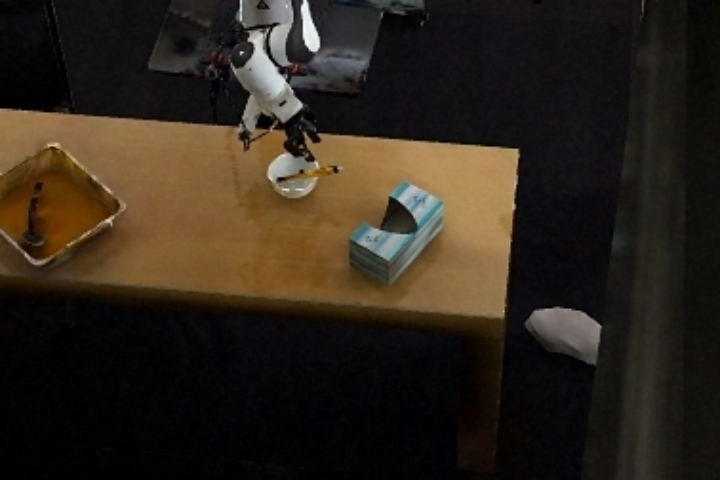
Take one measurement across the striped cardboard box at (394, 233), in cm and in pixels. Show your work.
Physical size ≈ 25.0 cm
Edges: (362, 270), (430, 194)
Size in the image = √((430 - 362)² + (270 - 194)²) = 102 px
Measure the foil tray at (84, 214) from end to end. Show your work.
Physical size ≈ 26.2 cm
Edges: (9, 241), (81, 165)
Size in the image = √((81 - 9)² + (241 - 165)²) = 105 px
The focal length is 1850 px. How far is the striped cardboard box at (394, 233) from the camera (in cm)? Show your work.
Depth = focal length × physical size / size in the image = 1850 × 25.0 / 102 = 453.4 cm
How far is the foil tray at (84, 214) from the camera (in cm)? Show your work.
Depth = focal length × physical size / size in the image = 1850 × 26.2 / 105 = 461.6 cm
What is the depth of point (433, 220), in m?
4.46
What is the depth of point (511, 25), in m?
6.15
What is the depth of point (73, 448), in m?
5.00
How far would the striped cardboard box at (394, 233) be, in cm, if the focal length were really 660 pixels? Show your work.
Depth = focal length × physical size / size in the image = 660 × 25.0 / 102 = 161.8 cm
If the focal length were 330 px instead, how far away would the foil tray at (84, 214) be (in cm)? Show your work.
Depth = focal length × physical size / size in the image = 330 × 26.2 / 105 = 82.3 cm
